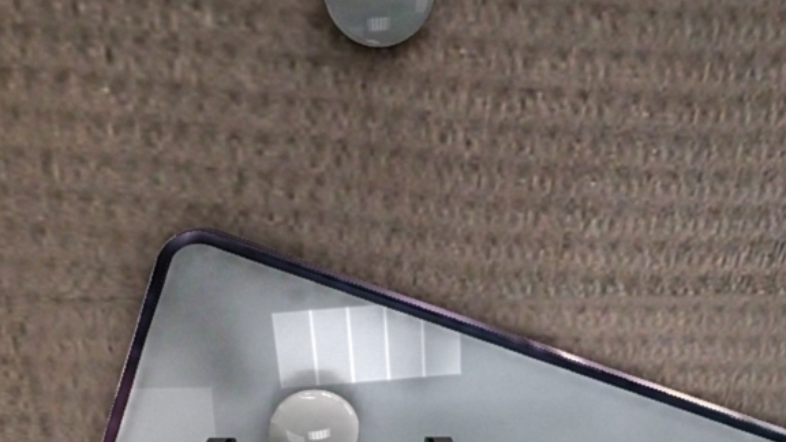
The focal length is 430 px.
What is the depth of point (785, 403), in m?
0.153
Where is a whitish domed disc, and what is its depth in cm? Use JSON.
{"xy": [306, 420], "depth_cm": 13.2}
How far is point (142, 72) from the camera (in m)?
0.120
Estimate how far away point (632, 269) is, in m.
0.139
